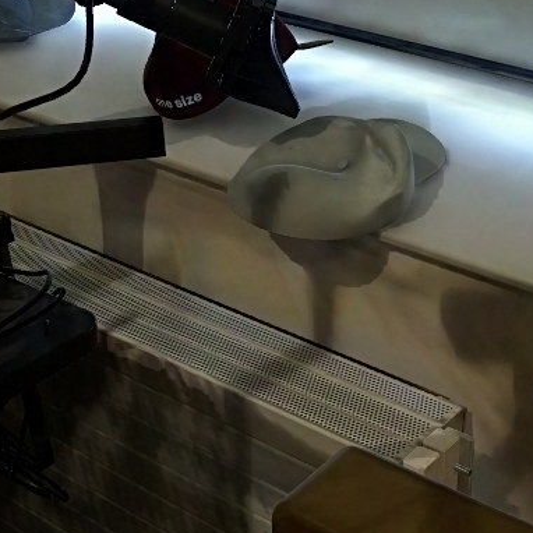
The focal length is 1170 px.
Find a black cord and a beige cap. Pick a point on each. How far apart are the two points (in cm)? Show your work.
Black cord: pixel (41, 314), depth ≈ 105.0 cm
Beige cap: pixel (307, 198), depth ≈ 113.1 cm
Difference across the image ≈ 25.4 cm
Depth difference = 113.1 - 105.0 = 8.1 cm
Straight-line distance = √(difference across the image² + depth difference²) = √(25.4² + 8.1²) = 26.7 cm
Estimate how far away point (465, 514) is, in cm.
91.3
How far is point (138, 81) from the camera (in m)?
1.529
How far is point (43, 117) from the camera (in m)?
1.416
